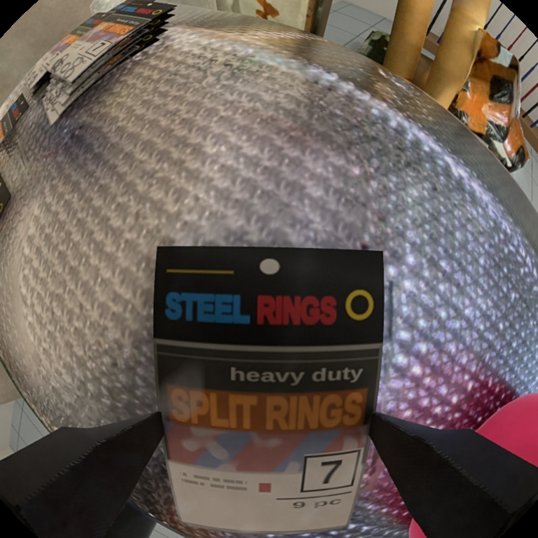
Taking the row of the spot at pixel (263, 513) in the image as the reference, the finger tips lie above it.
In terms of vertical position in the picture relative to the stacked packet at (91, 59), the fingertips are further down.
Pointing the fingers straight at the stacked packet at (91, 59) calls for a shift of 13.1 cm to the left and 20.7 cm up.
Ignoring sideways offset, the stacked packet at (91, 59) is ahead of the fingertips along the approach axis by 0.7 cm.
